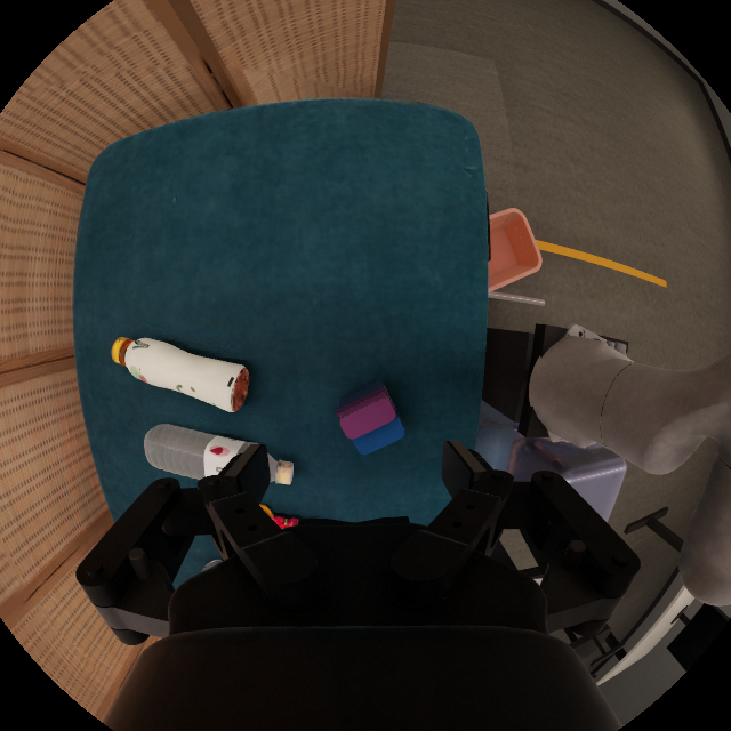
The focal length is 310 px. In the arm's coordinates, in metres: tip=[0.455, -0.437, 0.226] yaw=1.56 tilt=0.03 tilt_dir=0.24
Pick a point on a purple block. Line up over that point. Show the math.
Purple block: pixel (362, 415)
Spot straight below the gripper: (353, 367)
Gap right in the picture ≈ 0.009 m
Gap up in the picture ≈ -0.041 m
Picture right, in the arm's axes = (cos(yaw), sin(yaw)) = (cos(1.56), sin(1.56)) = (0.011, 1.000)
Picture up, in the arm's axes = (-sin(yaw), cos(yaw)) = (-1.000, 0.011)
Move = gap right × picture right + gap up × picture up = 0.009 × (0.011, 1.000) + (-0.041) × (-1.000, 0.011) = (0.041, 0.009) m
Target = tip + move = (0.455, -0.437) + (0.041, 0.009) = (0.496, -0.428) m
Distance to move = √(0.041² + 0.009²) = 0.042 m
Already lined up (within 0.02 m)? 0.042 ≥ 0.02, so no
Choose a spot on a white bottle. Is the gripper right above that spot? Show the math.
White bottle: pixel (143, 363)
Spot straight below the gripper: (353, 367)
Gap right in the picture ≈ -0.279 m
Gap up in the picture ≈ 0.022 m
Picture right, in the arm's axes = (cos(yaw), sin(yaw)) = (cos(1.56), sin(1.56)) = (0.011, 1.000)
Picture up, in the arm's axes = (-sin(yaw), cos(yaw)) = (-1.000, 0.011)
Move = gap right × picture right + gap up × picture up = -0.279 × (0.011, 1.000) + 0.022 × (-1.000, 0.011) = (-0.025, -0.279) m
Target = tip + move = (0.455, -0.437) + (-0.025, -0.279) = (0.430, -0.716) m
Distance to move = √((-0.025)² + (-0.279)²) = 0.280 m
Lined up (within 0.02 m)? 0.280 ≥ 0.02, so no
